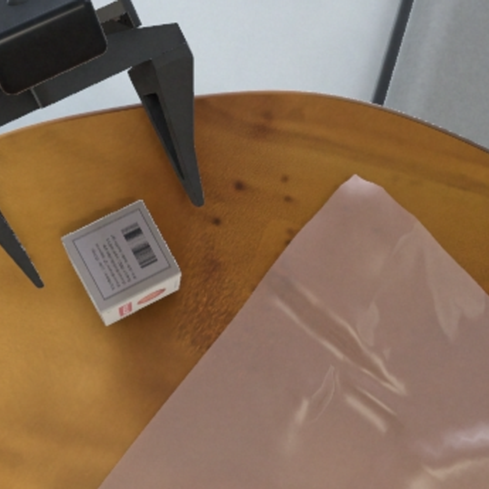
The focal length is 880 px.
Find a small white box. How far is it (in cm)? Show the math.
Position in the image: (135, 277)
Edges: (82, 282), (164, 241)
Size in the image = √((164 − 82)² + (282 − 241)²) = 92 px
True size ≈ 4.5 cm
Distance = focal length × true size ÷ size in the image = 880 × 4.5 ÷ 92 = 43.0 cm
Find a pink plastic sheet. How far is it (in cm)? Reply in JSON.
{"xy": [309, 420], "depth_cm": 47.3}
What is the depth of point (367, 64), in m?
1.116
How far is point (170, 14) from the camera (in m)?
1.089
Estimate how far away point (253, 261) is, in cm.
48.5
